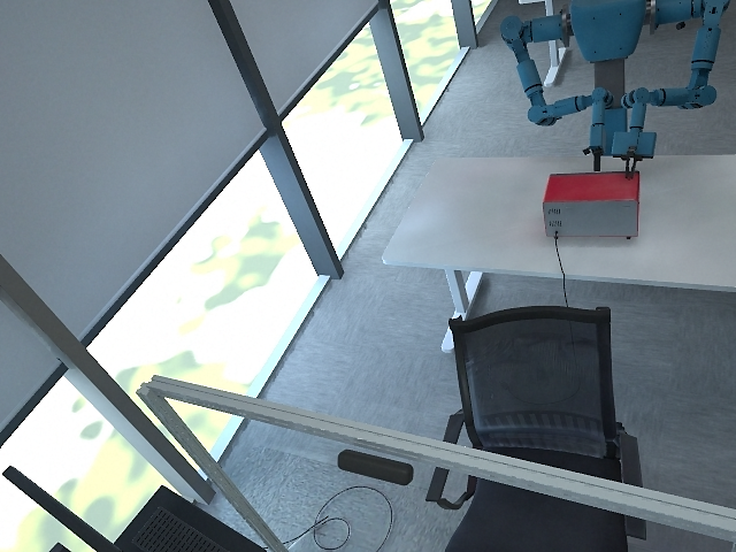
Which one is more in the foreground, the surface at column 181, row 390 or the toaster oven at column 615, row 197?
The surface at column 181, row 390.

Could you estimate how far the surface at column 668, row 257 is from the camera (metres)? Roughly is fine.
Approx. 2.2 m.

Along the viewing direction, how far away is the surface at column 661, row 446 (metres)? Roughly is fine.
Approx. 2.5 m.

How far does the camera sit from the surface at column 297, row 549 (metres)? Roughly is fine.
Approx. 2.6 m.

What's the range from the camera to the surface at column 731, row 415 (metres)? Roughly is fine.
Approx. 2.5 m.

